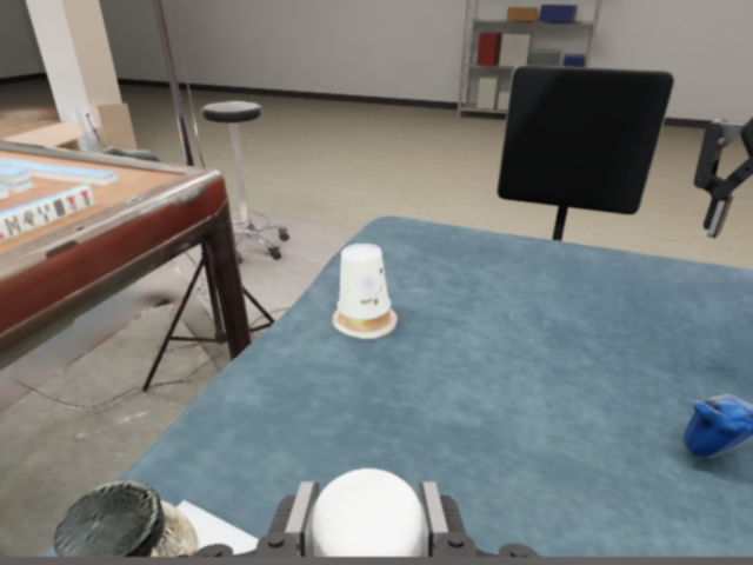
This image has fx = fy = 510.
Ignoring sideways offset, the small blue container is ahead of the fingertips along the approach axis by 249 millimeters.
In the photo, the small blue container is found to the right of the gripper.
